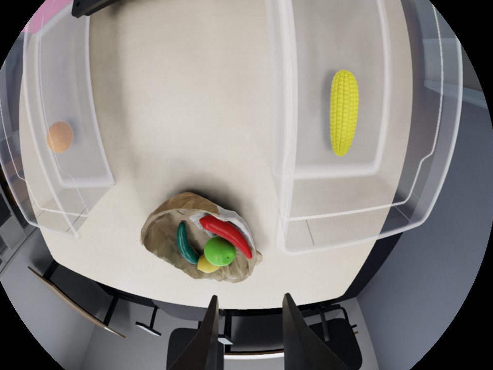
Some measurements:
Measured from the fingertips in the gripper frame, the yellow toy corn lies 9.1 cm right, 13.9 cm up and 7.9 cm forward.
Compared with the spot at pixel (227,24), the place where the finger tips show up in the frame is lower.
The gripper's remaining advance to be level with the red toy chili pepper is 12.6 cm.
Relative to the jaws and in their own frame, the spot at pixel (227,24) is 1.9 cm left, 21.2 cm up and 9.4 cm forward.
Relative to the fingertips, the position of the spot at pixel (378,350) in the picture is lower.
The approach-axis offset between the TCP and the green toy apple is 11.5 cm.
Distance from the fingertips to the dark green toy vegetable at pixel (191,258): 18.0 cm.
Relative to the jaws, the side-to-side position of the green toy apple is 3.5 cm left.
